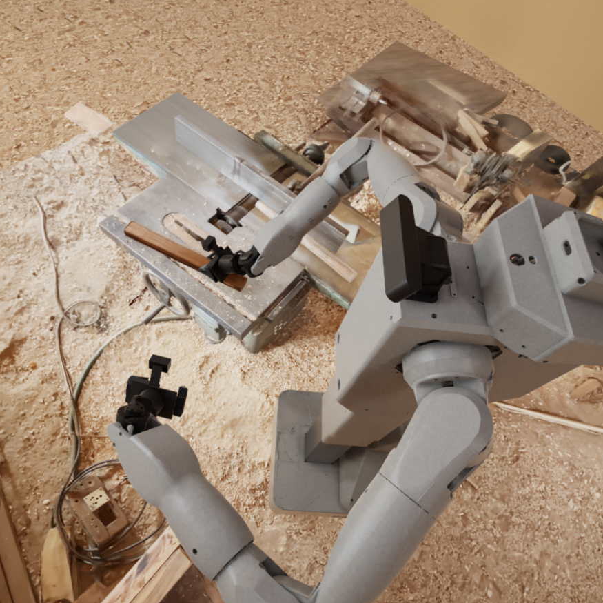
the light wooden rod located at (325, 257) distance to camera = 1.6 m.
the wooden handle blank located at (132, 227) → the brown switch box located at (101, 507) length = 1.2 m.
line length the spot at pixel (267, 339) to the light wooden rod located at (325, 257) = 0.9 m.
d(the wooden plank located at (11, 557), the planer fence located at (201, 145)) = 1.8 m.
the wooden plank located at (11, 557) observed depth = 1.7 m.
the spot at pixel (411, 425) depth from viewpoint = 0.8 m.
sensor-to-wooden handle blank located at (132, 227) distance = 1.5 m.
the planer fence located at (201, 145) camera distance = 1.7 m.
